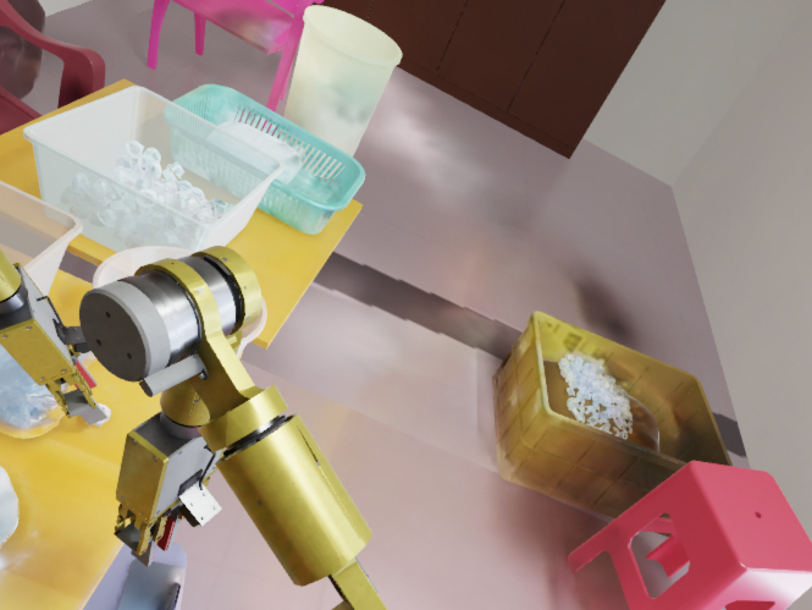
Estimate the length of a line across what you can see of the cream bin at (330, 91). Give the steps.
Actual size ~ 31.5 cm
Edge pixels: (296, 58), (379, 99)
Size in pixels = sqrt((379 - 296)**2 + (99 - 58)**2) = 93 px
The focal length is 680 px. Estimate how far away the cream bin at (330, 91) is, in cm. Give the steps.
Distance = focal length * actual size / size in pixels = 680 * 31.5 / 93 = 230.3 cm
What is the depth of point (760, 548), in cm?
142.5
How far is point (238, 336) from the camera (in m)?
0.530
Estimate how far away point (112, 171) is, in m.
1.196
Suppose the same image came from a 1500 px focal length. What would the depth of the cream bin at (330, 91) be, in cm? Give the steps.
Distance = focal length * actual size / size in pixels = 1500 * 31.5 / 93 = 508.1 cm
